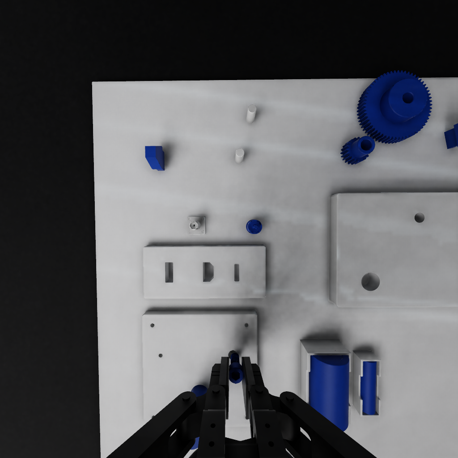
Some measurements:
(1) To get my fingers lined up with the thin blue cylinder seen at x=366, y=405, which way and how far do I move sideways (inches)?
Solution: Around 4.8 in right.
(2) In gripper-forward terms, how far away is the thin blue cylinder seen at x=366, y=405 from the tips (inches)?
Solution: Looks like 0.9 in.
